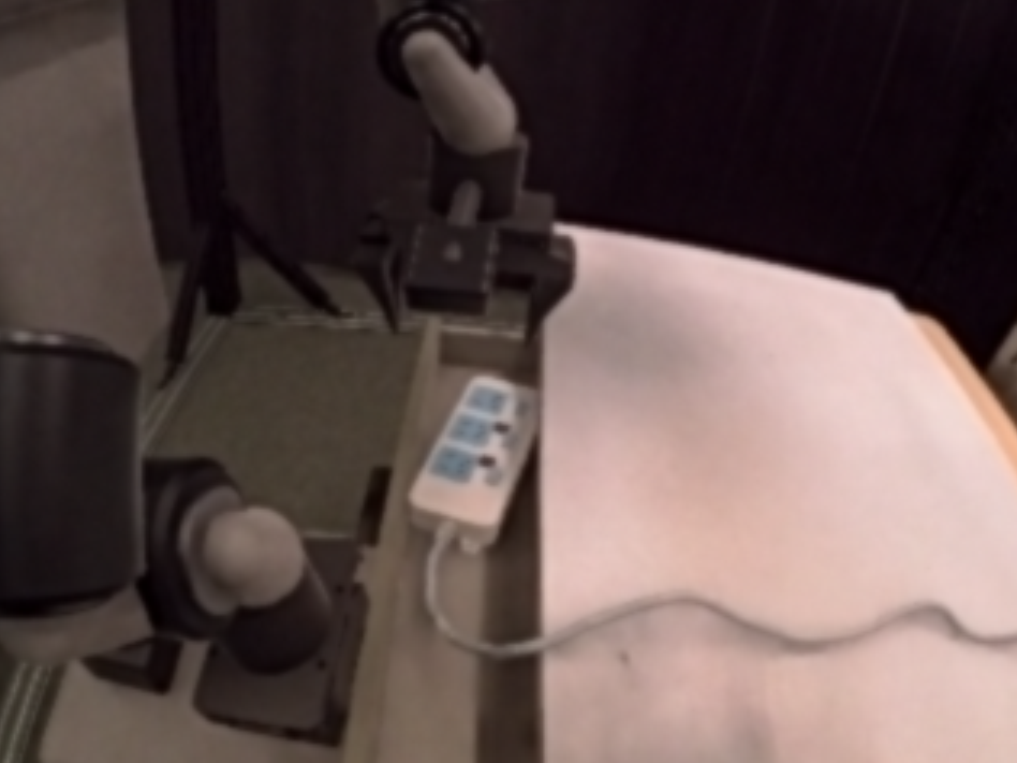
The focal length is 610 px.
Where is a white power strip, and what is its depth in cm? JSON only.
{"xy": [474, 500], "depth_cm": 45.1}
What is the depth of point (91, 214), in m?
0.278
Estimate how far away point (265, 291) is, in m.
1.601
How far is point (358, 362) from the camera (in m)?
1.438
